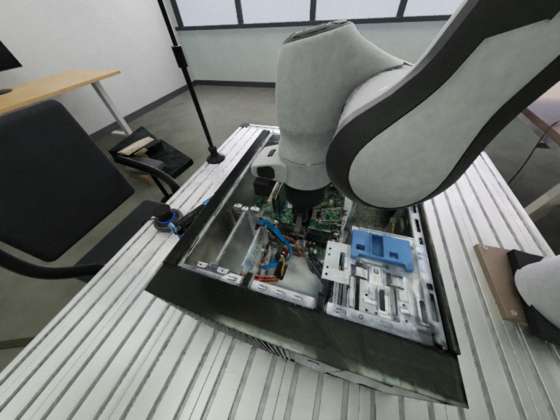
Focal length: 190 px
What's the camera's distance to the power cable at (280, 267) (cm)?
29
Of the chair at (68, 203) and the spot at pixel (514, 62), which is a longer way from the camera?
chair at (68, 203)
How much farther than the spot at pixel (402, 267) is the spot at pixel (133, 217) from the camera (cm)?
71
